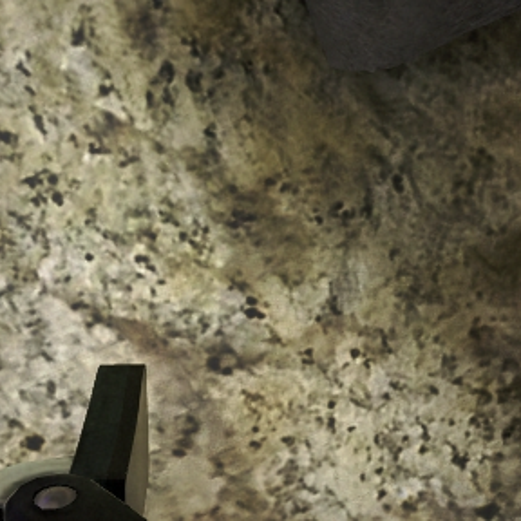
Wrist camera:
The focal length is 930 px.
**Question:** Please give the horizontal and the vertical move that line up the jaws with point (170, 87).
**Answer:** left by 5.0 centimetres, up by 2.5 centimetres

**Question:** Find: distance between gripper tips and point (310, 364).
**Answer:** 21.5 centimetres

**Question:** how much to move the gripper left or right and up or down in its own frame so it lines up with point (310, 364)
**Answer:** right by 0.3 centimetres, down by 8.7 centimetres

